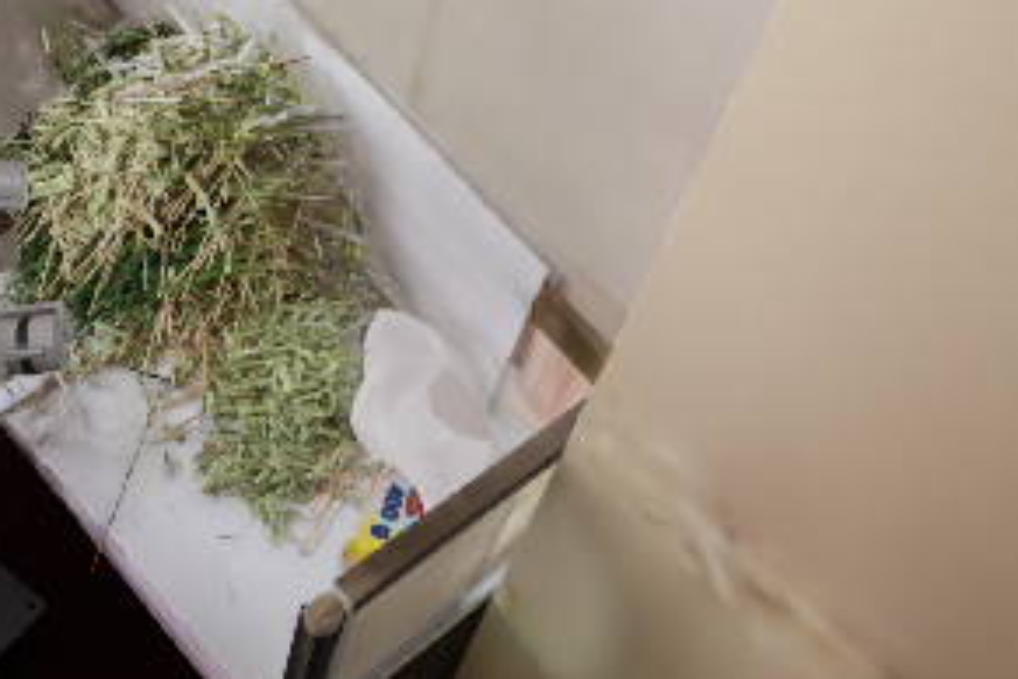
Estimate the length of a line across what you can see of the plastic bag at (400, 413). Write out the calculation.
Actual span ≈ 19.3 cm
Edge pixels: (360, 443), (469, 364)
Span in pixels = √((469 − 360)² + (443 − 364)²) = 135 px
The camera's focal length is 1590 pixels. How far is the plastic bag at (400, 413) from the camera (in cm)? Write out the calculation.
Depth = focal length × actual span / span in pixels = 1590 × 19.3 / 135 = 227.3 cm
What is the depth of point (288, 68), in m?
2.33
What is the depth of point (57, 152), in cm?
241.3
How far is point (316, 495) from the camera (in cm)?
224.5
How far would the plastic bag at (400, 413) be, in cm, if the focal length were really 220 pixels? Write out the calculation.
Depth = focal length × actual span / span in pixels = 220 × 19.3 / 135 = 31.5 cm
